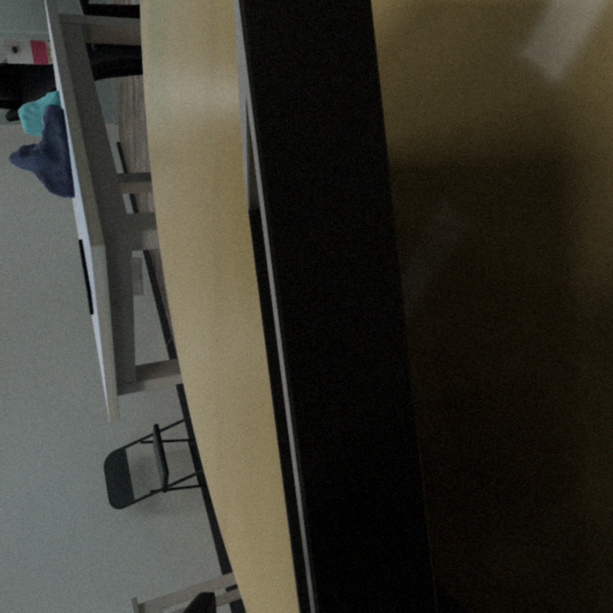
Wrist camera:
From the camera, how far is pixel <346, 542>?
64 mm
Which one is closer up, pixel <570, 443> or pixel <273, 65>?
pixel <273, 65>
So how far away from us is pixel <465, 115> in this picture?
115 mm
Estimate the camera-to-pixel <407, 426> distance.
64 mm
